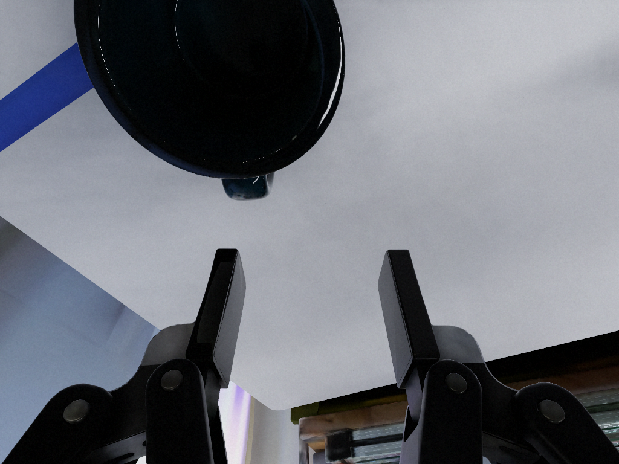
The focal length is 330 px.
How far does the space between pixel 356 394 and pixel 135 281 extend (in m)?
0.394

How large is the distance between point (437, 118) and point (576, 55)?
3.55 inches

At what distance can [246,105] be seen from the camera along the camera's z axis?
217 mm

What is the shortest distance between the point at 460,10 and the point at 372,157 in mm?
104

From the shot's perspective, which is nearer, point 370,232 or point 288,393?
point 370,232

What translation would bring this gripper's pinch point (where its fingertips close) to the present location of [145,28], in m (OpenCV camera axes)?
(-0.080, -0.108, 0.043)

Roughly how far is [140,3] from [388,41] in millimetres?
140

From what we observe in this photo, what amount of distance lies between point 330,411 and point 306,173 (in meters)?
0.442

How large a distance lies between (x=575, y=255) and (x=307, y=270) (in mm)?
266

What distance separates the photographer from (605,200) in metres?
0.288

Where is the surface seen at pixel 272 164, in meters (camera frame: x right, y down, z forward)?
(-0.018, -0.033, 0.161)

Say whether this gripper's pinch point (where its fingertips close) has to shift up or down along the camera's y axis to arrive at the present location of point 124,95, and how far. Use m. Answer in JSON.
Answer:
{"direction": "up", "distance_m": 0.069}

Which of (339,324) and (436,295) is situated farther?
(339,324)

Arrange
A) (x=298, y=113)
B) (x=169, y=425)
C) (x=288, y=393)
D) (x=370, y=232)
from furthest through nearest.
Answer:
1. (x=288, y=393)
2. (x=370, y=232)
3. (x=298, y=113)
4. (x=169, y=425)

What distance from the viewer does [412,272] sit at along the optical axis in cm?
10.1

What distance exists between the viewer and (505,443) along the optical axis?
0.074 metres

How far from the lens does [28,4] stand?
0.196m

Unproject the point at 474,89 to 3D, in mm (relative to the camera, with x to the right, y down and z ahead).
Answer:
(113, -98, 228)

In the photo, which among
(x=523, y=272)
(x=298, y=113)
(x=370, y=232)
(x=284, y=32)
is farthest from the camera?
(x=523, y=272)

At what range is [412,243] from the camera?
1.044 ft

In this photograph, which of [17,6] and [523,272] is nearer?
[17,6]

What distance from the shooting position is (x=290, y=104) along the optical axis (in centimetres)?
18.8

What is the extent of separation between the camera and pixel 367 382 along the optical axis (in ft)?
1.617

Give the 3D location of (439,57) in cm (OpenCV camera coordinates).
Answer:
(8.4, -11.3, 21.6)

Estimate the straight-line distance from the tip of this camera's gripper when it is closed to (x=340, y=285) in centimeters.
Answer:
24.4

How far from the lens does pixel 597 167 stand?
26.8cm

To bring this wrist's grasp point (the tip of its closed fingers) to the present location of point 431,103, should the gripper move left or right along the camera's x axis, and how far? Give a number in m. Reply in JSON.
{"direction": "right", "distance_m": 0.084}
